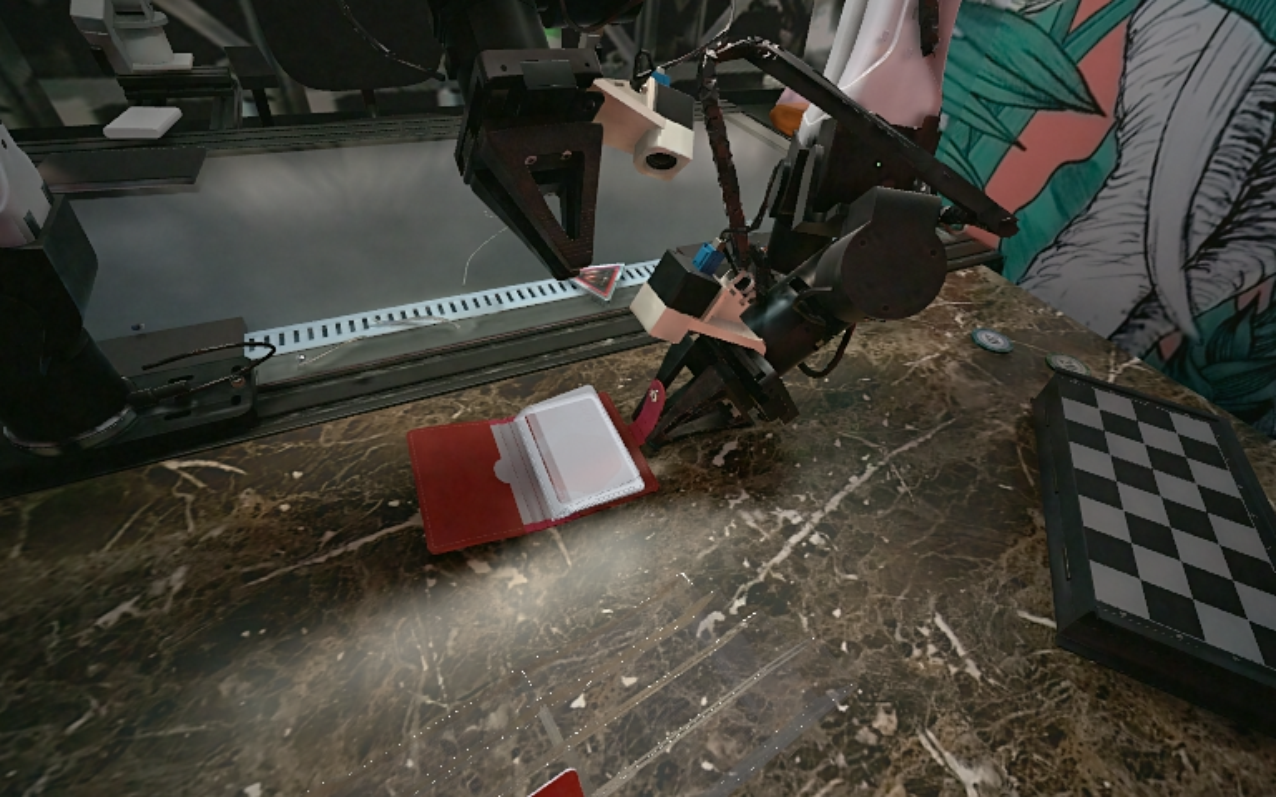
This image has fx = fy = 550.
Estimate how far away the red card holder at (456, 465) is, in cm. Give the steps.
True size: about 16.5 cm
Opposite edges: (417, 495), (647, 436)
Size in pixels = sqrt((647 - 417)^2 + (495 - 436)^2) = 237 px
Distance = focal length * true size / size in pixels = 550 * 16.5 / 237 = 38.3 cm
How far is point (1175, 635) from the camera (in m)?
0.30
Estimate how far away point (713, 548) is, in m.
0.36
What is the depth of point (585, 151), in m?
0.30
